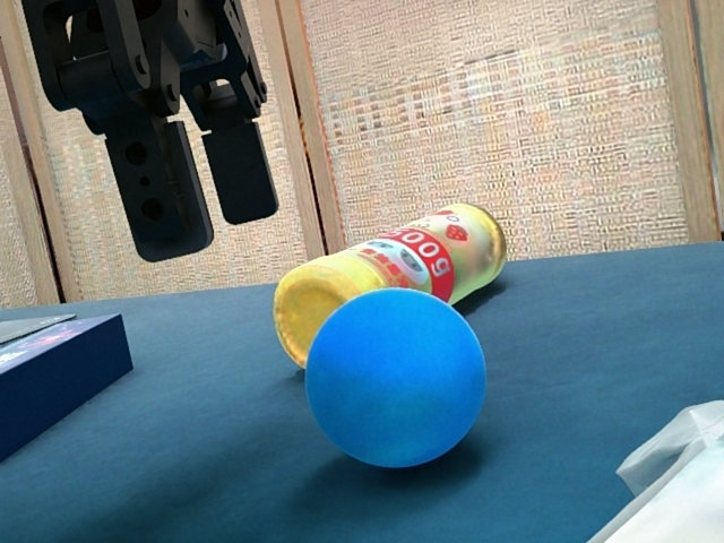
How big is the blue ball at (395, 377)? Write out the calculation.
Real span: about 6.1 cm
Edges: (305, 377), (486, 377)
Span in the image = 486 - 305 = 181 px
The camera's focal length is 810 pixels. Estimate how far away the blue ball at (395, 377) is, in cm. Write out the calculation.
Distance = focal length * real span / span in the image = 810 * 6.1 / 181 = 27.3 cm
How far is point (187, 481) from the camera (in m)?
0.32
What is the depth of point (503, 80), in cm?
89.9
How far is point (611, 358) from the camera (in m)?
0.36
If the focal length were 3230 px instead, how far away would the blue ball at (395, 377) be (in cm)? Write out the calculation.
Distance = focal length * real span / span in the image = 3230 * 6.1 / 181 = 108.9 cm
